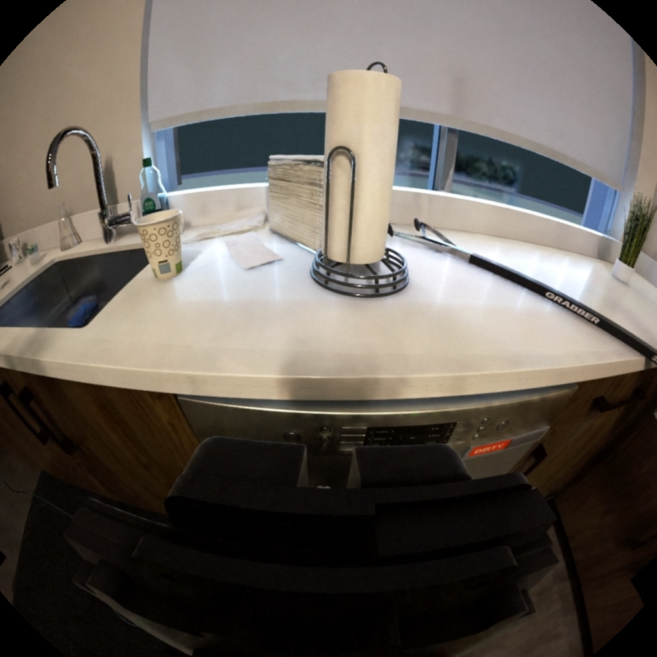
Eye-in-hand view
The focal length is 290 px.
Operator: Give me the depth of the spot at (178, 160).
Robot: 84.7 centimeters
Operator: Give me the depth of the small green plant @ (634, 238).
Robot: 54.1 centimeters
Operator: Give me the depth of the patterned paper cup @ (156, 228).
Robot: 40.1 centimeters
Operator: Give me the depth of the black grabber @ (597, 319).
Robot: 38.3 centimeters
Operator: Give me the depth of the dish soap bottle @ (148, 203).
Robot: 64.8 centimeters
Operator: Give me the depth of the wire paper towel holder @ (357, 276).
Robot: 41.1 centimeters
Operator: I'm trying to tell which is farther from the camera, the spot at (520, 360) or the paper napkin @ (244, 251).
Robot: the paper napkin @ (244, 251)
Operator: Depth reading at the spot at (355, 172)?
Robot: 33.0 centimeters
